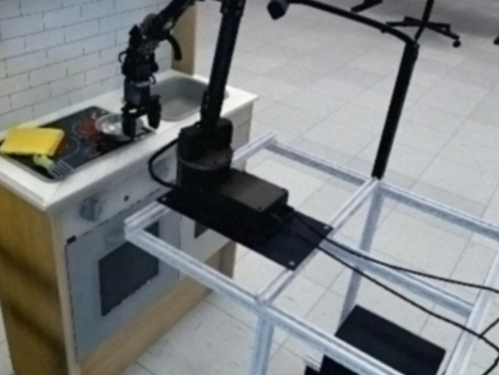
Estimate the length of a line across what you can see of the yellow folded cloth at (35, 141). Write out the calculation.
True size ≈ 10.3 cm
Opposite edges: (5, 140), (59, 142)
Size in the image = √((59 − 5)² + (142 − 140)²) = 54 px
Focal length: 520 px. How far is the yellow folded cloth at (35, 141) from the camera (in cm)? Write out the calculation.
Distance = focal length × true size ÷ size in the image = 520 × 10.3 ÷ 54 = 99.2 cm
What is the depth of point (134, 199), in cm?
107.5
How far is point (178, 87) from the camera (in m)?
1.40
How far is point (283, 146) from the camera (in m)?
1.17
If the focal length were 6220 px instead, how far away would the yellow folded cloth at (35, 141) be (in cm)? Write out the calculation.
Distance = focal length × true size ÷ size in the image = 6220 × 10.3 ÷ 54 = 1186.4 cm
